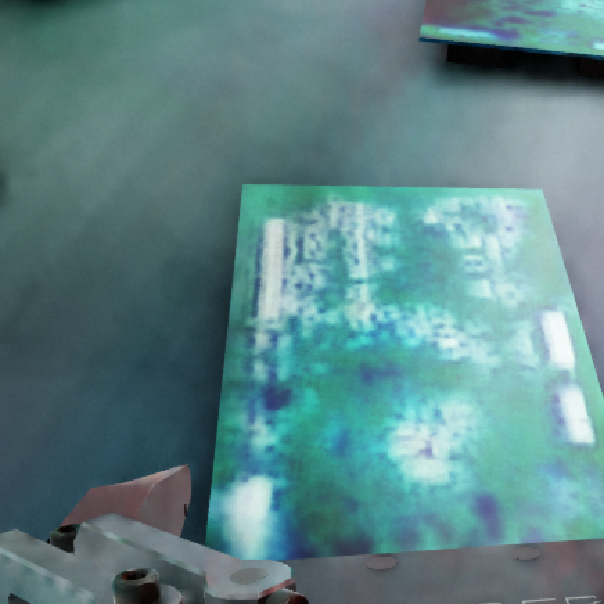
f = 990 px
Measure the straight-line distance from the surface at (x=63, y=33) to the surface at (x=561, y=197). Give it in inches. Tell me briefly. The real-world distance between the surface at (x=63, y=33) and the surface at (x=561, y=197) is approximately 8.9 in.
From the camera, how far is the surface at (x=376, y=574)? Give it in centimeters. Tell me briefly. Seen from the camera, the surface at (x=376, y=574) lies at a depth of 13.3 cm.
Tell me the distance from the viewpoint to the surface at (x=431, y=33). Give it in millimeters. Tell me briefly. From the viewpoint of this photo, the surface at (x=431, y=33) is 412 mm away.
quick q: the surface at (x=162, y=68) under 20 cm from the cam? no
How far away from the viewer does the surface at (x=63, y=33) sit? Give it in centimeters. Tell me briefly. From where the picture was taken, the surface at (x=63, y=33) is about 43.7 cm away.
